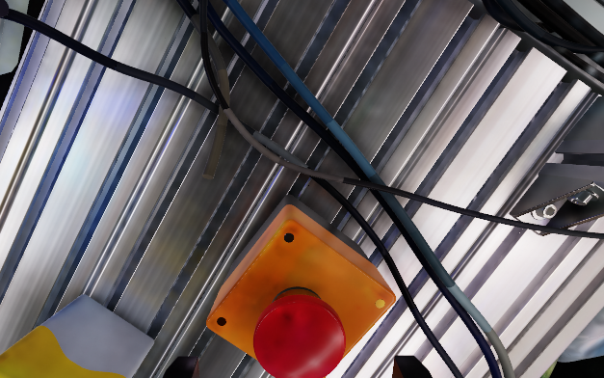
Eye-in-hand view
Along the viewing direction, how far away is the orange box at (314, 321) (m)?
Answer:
0.104m from the camera.
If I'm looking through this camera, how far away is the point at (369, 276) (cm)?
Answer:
The point at (369, 276) sits about 12.7cm away.
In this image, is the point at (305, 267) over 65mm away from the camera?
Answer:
Yes
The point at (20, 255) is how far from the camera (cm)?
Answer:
Its depth is about 18.7cm.
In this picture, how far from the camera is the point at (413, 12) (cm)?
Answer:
I'd estimate 17.1cm.
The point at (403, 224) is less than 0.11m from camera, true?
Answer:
No
